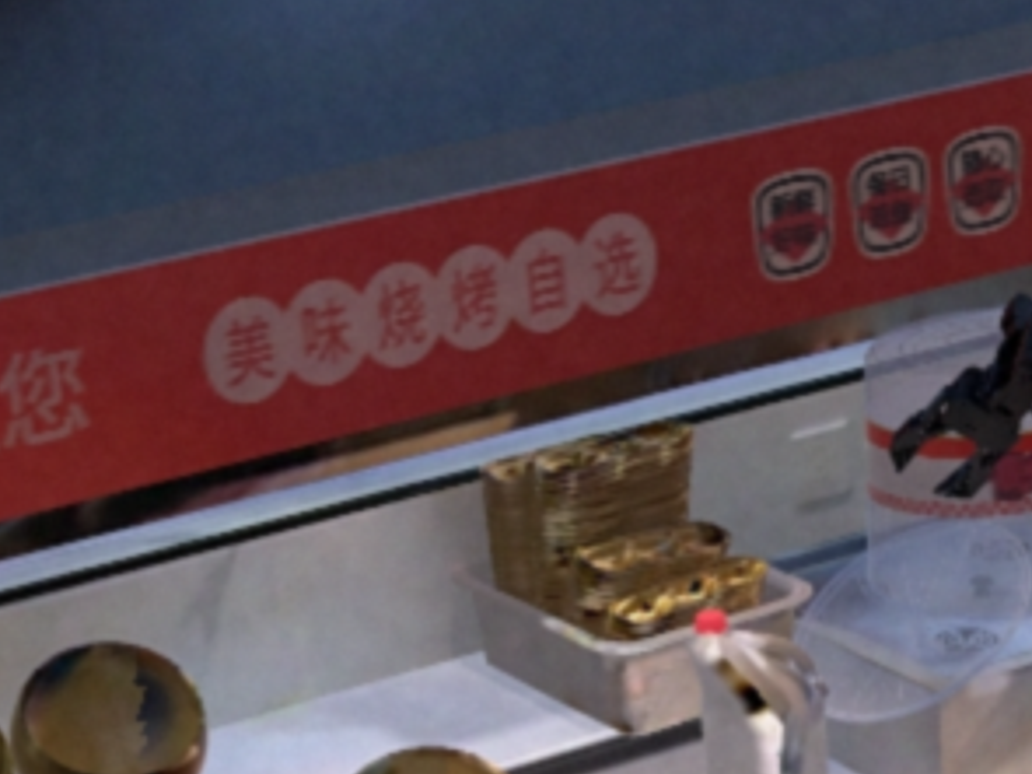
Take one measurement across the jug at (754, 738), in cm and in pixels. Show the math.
Physical span ≈ 13.5 cm
Opposite edges: (703, 745), (824, 730)
Apparent span = √((824 − 703)² + (745 − 730)²) = 122 px
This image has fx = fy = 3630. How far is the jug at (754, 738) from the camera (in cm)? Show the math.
Depth = focal length × physical span / apparent span = 3630 × 13.5 / 122 = 401.7 cm
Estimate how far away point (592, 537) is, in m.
4.116
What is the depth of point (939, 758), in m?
3.969
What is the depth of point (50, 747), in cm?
392.8
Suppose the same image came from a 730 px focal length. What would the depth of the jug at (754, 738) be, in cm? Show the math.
Depth = focal length × physical span / apparent span = 730 × 13.5 / 122 = 80.8 cm
